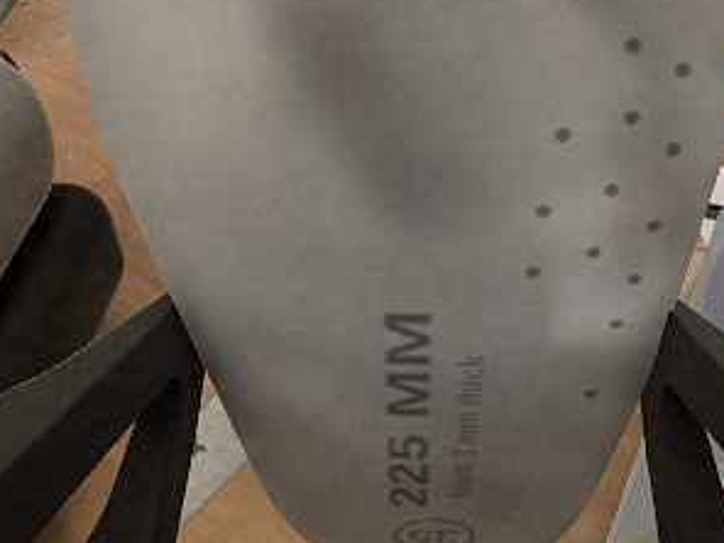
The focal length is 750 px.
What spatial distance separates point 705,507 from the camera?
95 mm

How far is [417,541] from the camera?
148 mm

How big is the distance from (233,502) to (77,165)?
1.047 feet

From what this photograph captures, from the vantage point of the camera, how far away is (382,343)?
108 millimetres

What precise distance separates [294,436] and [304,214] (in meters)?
0.05

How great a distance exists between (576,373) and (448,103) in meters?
0.05

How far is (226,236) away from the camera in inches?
3.84

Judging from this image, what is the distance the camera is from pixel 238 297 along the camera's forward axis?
10.4cm

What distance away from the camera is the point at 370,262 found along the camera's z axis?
0.10 meters

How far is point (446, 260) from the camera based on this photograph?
97 millimetres

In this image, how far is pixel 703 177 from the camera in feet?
0.28

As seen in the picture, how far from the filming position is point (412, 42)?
79 mm

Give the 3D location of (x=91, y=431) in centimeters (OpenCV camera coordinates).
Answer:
(-3.0, 1.9, 8.0)

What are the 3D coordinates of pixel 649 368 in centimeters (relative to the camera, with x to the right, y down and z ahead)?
(4.3, 1.6, 10.8)

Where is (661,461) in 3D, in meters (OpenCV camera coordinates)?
(0.043, 0.029, 0.102)
